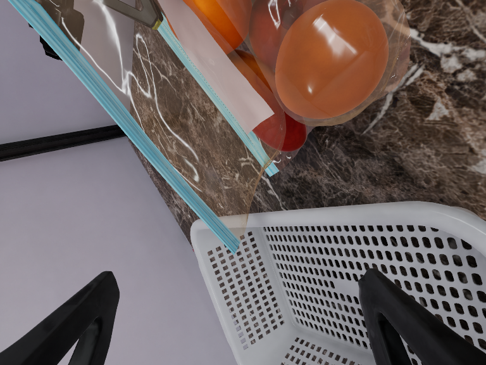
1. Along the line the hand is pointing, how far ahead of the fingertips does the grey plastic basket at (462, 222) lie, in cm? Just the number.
3.1
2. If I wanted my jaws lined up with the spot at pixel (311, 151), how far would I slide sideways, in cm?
right by 8.3
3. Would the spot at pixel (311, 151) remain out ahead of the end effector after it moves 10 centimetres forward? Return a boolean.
True
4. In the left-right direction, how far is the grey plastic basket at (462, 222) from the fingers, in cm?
right by 10.7
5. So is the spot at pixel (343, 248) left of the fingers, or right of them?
right
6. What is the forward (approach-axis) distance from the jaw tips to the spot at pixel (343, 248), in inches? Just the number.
5.9
